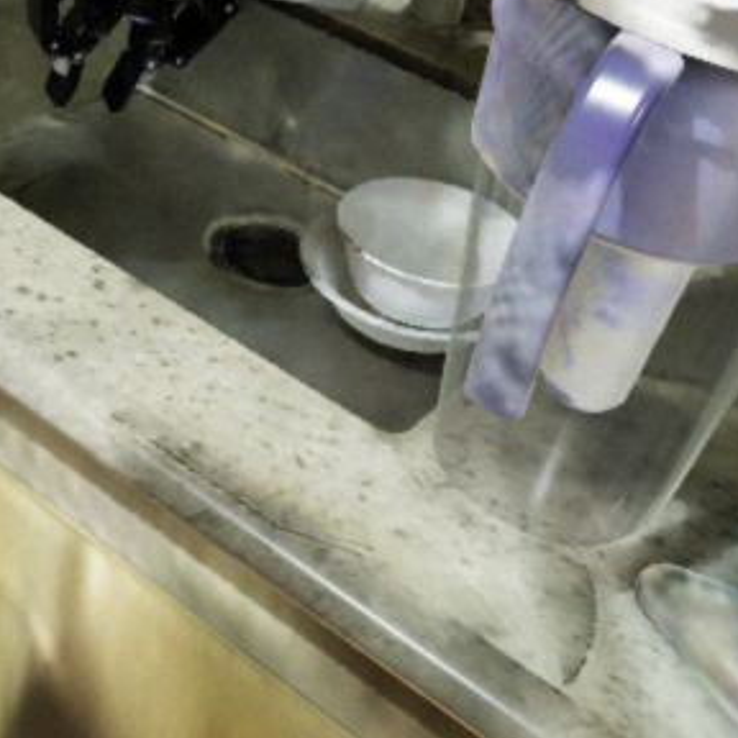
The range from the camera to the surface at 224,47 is 1021 millimeters.
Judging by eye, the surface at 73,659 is 679 millimeters from the camera.
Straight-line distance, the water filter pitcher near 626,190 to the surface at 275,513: 209 millimeters.
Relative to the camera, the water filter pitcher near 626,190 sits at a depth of 388 millimeters.
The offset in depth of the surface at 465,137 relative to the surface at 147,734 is 255 millimeters.
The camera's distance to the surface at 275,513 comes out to 509 millimeters.
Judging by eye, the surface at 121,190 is 960 millimeters from the camera.
